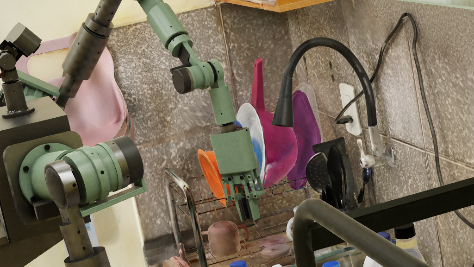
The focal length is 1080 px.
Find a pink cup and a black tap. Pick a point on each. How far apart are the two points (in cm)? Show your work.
Pink cup: at (218, 235), depth ≈ 281.4 cm
Black tap: at (285, 98), depth ≈ 239.5 cm
Difference in the image plane ≈ 37.5 cm
Depth difference = 281.4 − 239.5 = 41.9 cm
Distance = √(difference in the image plane² + depth difference²) = √(37.5² + 41.9²) = 56.2 cm
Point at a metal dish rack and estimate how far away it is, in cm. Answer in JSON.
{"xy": [169, 192], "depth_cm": 284.4}
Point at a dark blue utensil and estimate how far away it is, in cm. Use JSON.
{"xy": [367, 176], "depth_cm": 261.1}
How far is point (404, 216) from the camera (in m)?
1.782
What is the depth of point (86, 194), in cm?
182.1
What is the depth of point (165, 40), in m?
2.443
